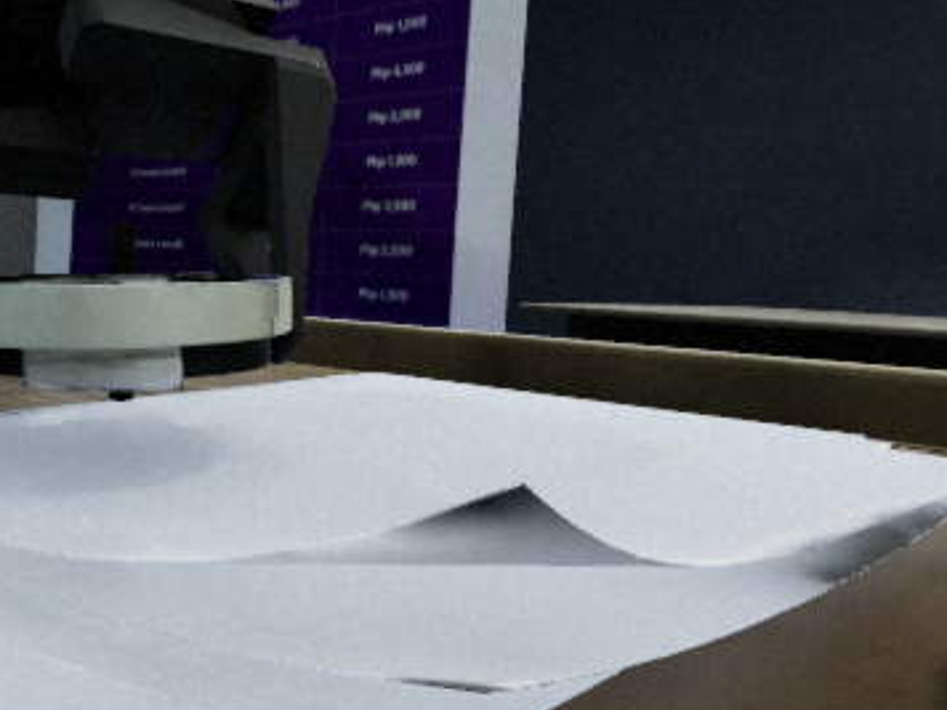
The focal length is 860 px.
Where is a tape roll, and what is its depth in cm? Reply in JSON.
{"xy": [97, 339], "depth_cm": 16.8}
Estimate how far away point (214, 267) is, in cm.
108.5
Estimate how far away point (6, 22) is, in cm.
22.6
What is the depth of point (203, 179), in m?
1.097
